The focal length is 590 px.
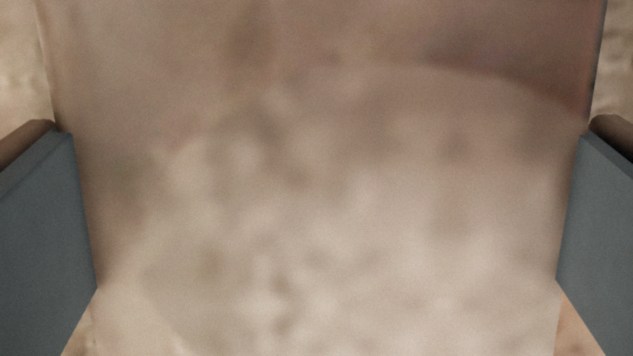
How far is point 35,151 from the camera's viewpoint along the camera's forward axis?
0.065 m

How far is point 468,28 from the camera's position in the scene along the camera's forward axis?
6.6 cm

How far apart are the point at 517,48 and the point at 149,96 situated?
1.68 inches

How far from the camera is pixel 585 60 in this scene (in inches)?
2.66

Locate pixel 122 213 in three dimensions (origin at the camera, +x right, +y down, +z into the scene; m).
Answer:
(-0.024, 0.004, 0.074)

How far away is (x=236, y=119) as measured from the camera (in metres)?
0.070

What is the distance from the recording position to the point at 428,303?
0.080 metres

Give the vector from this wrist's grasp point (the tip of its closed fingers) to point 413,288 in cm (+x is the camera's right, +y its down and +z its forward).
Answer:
(1.2, 1.2, 0.1)

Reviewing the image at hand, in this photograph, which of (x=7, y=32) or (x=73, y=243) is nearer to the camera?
(x=73, y=243)

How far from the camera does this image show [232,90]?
69 millimetres

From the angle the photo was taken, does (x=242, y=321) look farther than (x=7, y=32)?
No

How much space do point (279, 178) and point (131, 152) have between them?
1.8 cm

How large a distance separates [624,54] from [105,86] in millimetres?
120

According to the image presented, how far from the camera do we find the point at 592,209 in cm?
6.8

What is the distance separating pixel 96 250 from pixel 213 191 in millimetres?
18

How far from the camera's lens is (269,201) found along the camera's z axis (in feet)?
0.243

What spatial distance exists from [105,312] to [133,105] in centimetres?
2.9

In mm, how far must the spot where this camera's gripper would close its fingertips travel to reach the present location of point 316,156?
8

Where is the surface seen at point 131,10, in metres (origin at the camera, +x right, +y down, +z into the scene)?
(-0.020, -0.019, 0.065)

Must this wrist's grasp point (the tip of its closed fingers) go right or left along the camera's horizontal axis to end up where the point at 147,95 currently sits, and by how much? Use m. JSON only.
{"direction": "left", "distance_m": 0.021}

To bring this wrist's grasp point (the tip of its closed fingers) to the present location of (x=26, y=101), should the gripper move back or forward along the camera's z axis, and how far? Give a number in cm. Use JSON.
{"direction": "forward", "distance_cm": 4.8}

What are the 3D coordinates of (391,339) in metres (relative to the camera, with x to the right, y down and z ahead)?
(0.010, 0.022, 0.082)

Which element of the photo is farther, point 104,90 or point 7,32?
point 7,32

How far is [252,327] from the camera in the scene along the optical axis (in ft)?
0.266
